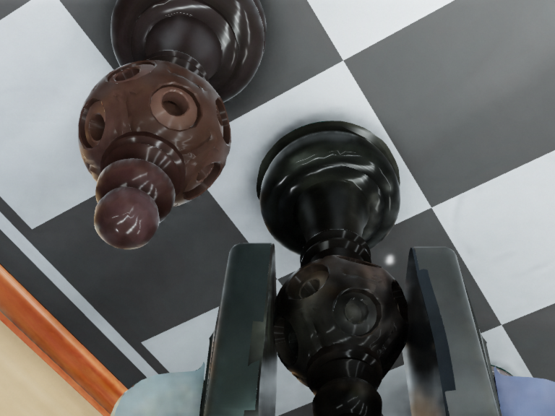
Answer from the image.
Which of these two is further from the camera: the spot at pixel <237, 19>, the dark brown pawn seen at <144, 143>? Reply in plain English.
For the spot at pixel <237, 19> versus the dark brown pawn seen at <144, 143>, the deeper object is the spot at pixel <237, 19>.
Which of these two is further from the camera: the spot at pixel <229, 309>, the spot at pixel <1, 160>? Reply in plain English.
For the spot at pixel <229, 309> versus the spot at pixel <1, 160>, the deeper object is the spot at pixel <1, 160>.
Which of these two is further from the camera: the spot at pixel <459, 313>, the spot at pixel <213, 217>? Reply in plain English.
For the spot at pixel <459, 313> versus the spot at pixel <213, 217>, the deeper object is the spot at pixel <213, 217>.
Which of these two is further from the camera: the spot at pixel <116, 258>, the spot at pixel <6, 79>? Reply in plain English.
For the spot at pixel <116, 258> versus the spot at pixel <6, 79>, the deeper object is the spot at pixel <116, 258>.
